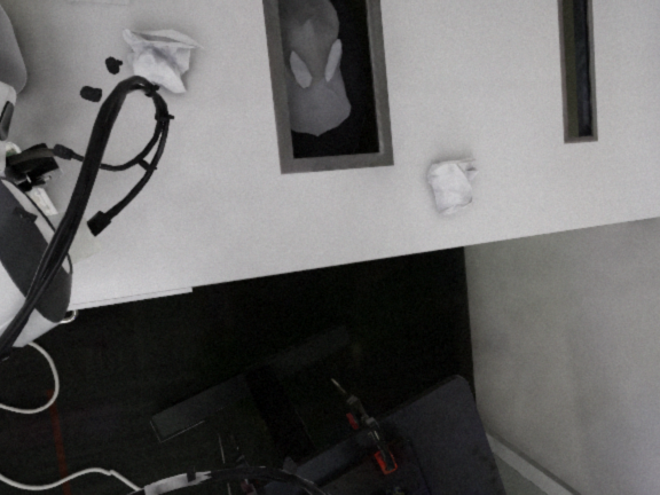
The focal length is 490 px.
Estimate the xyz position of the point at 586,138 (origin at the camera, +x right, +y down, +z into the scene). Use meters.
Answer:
(0.427, -0.182, 0.811)

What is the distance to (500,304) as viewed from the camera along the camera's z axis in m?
1.467

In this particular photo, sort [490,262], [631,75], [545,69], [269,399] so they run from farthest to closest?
[490,262]
[269,399]
[631,75]
[545,69]

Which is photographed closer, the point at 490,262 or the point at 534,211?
the point at 534,211

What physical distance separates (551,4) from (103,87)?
0.675 m

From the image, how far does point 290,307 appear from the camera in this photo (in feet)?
5.161

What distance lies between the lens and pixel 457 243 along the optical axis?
0.752 metres

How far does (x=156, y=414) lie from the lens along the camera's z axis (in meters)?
1.396

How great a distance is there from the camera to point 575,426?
1219 mm

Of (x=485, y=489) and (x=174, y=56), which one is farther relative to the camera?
(x=485, y=489)

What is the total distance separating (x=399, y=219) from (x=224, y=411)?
106.8 cm

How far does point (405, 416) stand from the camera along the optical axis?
0.832m

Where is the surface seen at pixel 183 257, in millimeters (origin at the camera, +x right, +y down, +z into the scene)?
(-185, 12, 636)

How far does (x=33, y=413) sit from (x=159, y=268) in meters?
1.049

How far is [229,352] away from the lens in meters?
1.526

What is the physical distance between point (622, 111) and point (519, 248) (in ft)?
1.850

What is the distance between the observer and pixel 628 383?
3.426 feet

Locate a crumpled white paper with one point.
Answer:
(155, 52)
